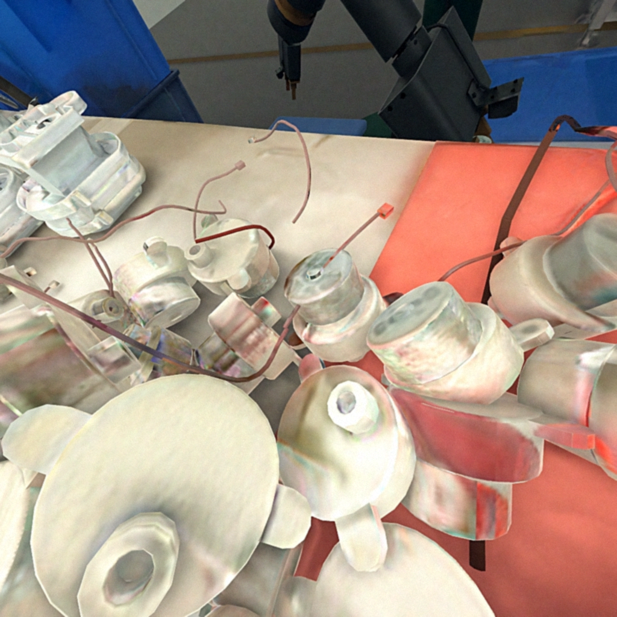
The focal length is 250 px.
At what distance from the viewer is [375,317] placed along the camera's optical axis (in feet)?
0.249

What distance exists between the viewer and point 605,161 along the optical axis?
3.25 inches

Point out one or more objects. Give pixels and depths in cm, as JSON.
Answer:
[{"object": "off-white motor", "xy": [473, 350], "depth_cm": 5.3}, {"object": "white housing", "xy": [65, 155], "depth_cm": 14.4}, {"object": "dark brown cord", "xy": [513, 205], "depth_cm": 10.0}]

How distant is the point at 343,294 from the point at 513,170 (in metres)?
0.104

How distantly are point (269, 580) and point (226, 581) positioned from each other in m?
0.017

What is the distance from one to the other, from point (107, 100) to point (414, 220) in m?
0.893

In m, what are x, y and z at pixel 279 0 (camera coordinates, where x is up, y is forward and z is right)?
(0.314, 0.257, -0.029)

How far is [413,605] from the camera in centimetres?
4.3

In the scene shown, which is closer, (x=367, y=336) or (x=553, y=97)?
(x=367, y=336)

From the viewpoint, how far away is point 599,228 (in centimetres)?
6.2

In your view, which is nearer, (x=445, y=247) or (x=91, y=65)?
(x=445, y=247)

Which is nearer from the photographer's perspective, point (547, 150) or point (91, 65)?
point (547, 150)

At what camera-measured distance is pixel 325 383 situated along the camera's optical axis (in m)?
0.065

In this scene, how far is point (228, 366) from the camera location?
0.257ft

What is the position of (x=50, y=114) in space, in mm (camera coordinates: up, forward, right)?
(113, 146, -150)

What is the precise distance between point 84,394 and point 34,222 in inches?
9.02

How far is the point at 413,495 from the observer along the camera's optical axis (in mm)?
54

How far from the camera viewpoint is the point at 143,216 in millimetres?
91
